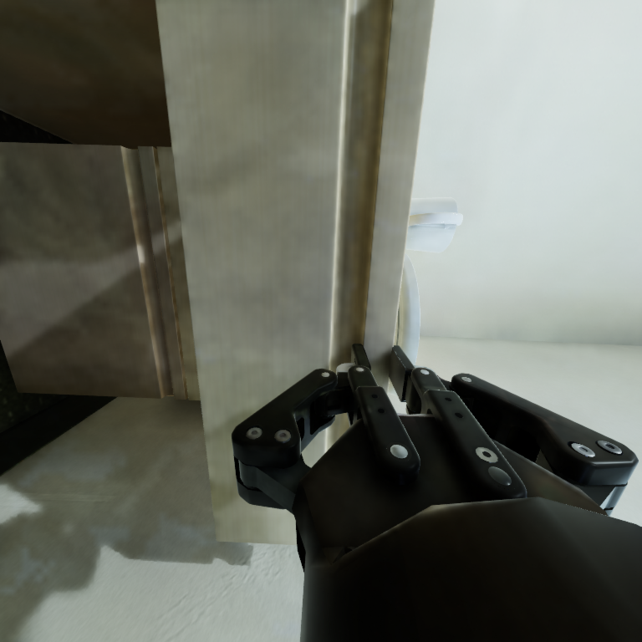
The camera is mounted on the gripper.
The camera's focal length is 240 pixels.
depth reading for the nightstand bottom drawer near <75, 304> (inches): 14.8
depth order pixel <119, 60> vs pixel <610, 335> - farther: pixel <610, 335>
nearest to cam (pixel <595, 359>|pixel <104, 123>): pixel <104, 123>
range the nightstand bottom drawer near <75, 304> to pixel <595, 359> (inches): 63.7
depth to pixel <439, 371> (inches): 31.3
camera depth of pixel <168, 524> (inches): 12.6
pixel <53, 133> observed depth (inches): 18.4
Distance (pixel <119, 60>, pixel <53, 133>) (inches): 13.5
